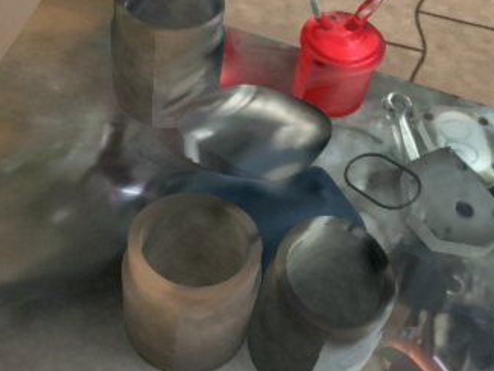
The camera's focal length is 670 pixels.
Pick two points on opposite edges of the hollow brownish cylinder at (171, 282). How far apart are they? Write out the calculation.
Physical size ~ 11.2 cm
Opposite edges: (121, 280), (259, 287)
Apparent size = sqrt((259 - 121)**2 + (287 - 280)**2) = 138 px
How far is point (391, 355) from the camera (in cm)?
64.2
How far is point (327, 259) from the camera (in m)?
0.61
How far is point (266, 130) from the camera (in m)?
0.71
